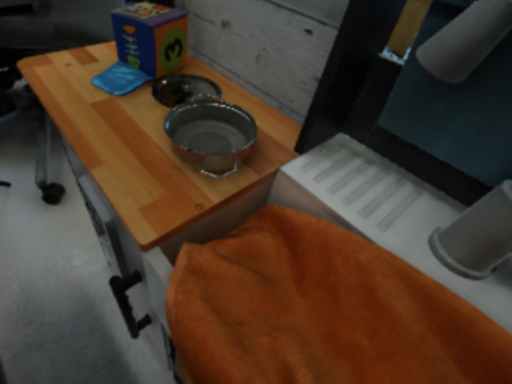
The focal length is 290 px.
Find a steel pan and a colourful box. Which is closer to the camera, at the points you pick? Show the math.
Steel pan: pixel (209, 142), depth ~ 33.0 cm
Colourful box: pixel (145, 32), depth ~ 37.8 cm
Comparison: 33.0 < 37.8
Closer to the camera: steel pan
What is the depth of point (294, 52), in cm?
33.8
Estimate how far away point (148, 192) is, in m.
0.27
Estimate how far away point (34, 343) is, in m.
0.67
